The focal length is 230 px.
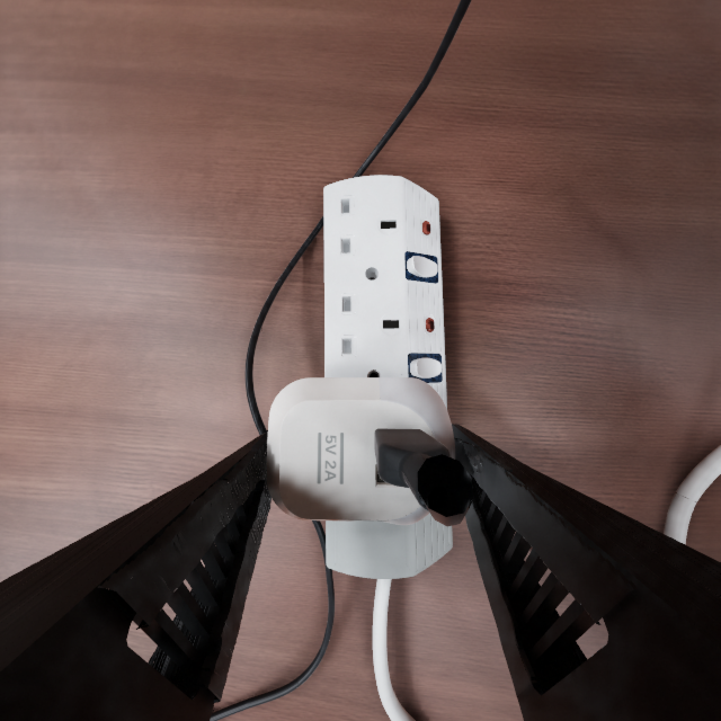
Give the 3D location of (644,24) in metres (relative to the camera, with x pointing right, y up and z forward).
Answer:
(0.190, 0.224, 0.153)

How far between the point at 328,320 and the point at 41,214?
0.221 metres

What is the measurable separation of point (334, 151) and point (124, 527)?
0.206m

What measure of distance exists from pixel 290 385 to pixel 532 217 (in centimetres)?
18.1

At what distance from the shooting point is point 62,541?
0.143 meters

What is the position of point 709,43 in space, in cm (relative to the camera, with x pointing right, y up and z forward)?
(22.9, 20.8, 15.1)

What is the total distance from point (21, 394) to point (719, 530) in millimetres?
436

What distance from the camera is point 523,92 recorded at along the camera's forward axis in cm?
15.2

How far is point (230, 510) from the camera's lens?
0.199 feet

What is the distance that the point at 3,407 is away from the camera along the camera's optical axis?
15.0 centimetres

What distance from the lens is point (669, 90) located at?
14.9 centimetres

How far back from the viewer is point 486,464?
6.5 centimetres

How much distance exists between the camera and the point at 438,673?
132mm

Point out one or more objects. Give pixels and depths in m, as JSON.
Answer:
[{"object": "white power strip", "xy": [395, 275], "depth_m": 0.121}, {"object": "black charger cable", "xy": [450, 507], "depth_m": 0.029}]

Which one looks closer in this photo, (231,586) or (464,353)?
(231,586)

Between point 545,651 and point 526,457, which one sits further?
point 526,457

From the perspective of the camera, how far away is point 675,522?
12.9cm

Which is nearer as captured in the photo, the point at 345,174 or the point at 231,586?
the point at 231,586
